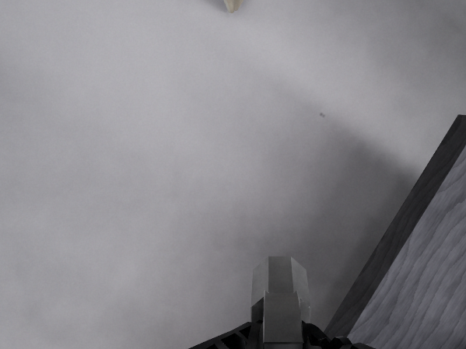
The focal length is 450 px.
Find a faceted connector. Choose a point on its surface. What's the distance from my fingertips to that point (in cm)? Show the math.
Where the fingertips would meet: pixel (280, 328), depth: about 12.1 cm
Faceted connector: pixel (285, 295), depth: about 11.7 cm
Forward = object depth - fingertip depth = 11.7 - 12.1 = -0.4 cm
Right of the fingertips: about 0.1 cm
Down from the fingertips: about -1.0 cm
Distance = sqrt(forward^2 + right^2 + down^2) = sqrt((-0.4)^2 + 0.1^2 + (-1.0)^2) = 1.1 cm
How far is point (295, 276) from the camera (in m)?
0.127
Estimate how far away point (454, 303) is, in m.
0.179
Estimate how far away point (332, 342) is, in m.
0.102
